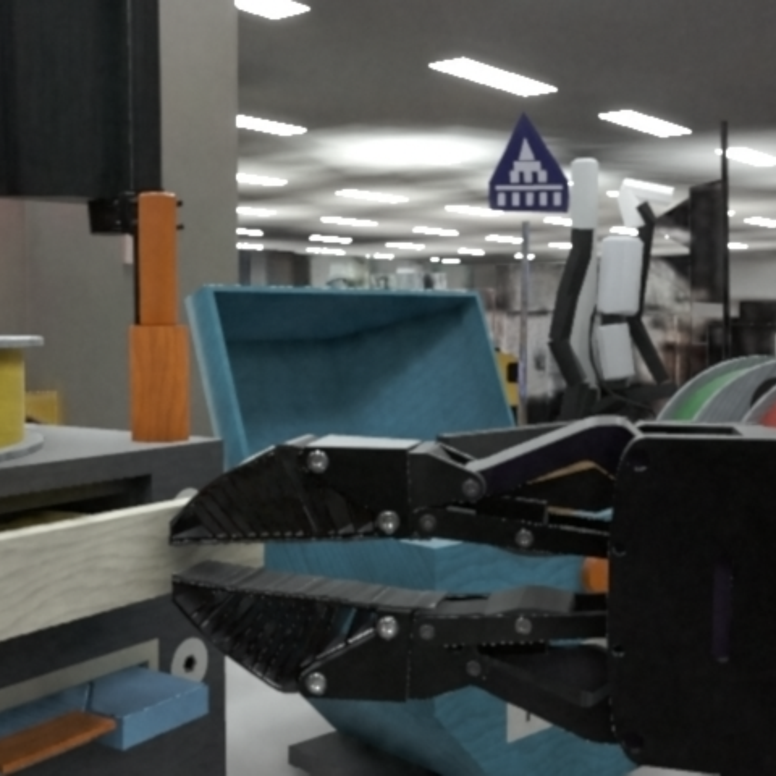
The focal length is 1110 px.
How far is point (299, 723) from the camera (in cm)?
57.5
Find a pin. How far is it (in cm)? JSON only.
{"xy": [157, 219], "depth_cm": 41.7}
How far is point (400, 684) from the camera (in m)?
0.299
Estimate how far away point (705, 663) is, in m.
0.262
